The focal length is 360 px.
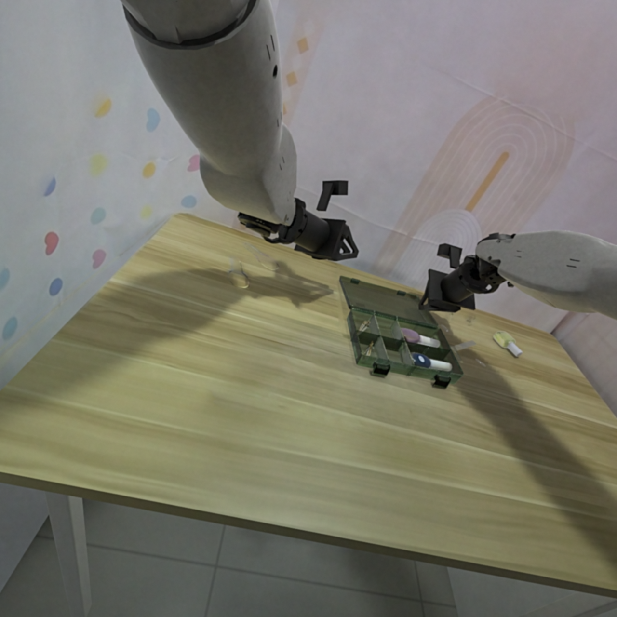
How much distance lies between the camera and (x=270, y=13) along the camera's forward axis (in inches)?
9.93

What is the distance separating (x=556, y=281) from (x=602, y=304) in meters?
0.06

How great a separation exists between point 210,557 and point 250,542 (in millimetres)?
113

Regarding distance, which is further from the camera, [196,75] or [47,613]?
[47,613]

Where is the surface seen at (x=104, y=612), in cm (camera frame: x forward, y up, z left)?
(81.3, -68.7, 46.1)

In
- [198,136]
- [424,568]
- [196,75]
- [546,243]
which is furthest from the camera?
[424,568]

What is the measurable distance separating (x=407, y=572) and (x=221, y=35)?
4.409 ft

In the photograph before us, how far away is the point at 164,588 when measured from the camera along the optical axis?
2.883 feet

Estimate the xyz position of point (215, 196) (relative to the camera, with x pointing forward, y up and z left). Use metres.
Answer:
(0.455, 0.141, 0.118)

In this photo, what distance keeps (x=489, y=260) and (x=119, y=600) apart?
42.59 inches

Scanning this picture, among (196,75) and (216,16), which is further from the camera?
(196,75)

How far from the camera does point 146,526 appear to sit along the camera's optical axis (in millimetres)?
967

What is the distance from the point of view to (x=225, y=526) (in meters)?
1.03

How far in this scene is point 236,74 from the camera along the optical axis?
0.831ft

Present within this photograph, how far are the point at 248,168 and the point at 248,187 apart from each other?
32mm

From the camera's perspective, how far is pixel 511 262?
1.773 feet

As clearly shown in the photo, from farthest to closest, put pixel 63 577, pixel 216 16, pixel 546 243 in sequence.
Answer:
pixel 63 577 > pixel 546 243 > pixel 216 16

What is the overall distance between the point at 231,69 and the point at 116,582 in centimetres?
109.9

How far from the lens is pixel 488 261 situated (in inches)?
22.75

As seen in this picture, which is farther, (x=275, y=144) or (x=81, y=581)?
(x=81, y=581)

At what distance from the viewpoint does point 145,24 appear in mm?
225

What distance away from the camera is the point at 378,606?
3.263 feet

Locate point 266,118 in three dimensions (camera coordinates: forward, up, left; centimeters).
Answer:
(31.0, 16.4, 3.6)
